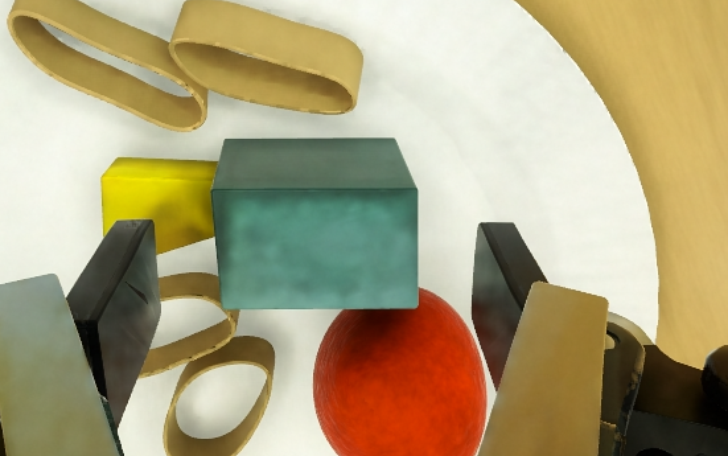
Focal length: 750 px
distance camera to the red egg-shaped toy @ (x=403, y=435): 16 cm
camera-to-teal block @ (x=333, y=220) distance: 15 cm
camera range to the rubber band @ (x=167, y=116): 17 cm
the point at (x=515, y=143) distance to camera: 17 cm
the point at (x=422, y=83) depth value: 17 cm
closer one (the point at (x=502, y=321), the point at (x=465, y=3)): the point at (x=502, y=321)
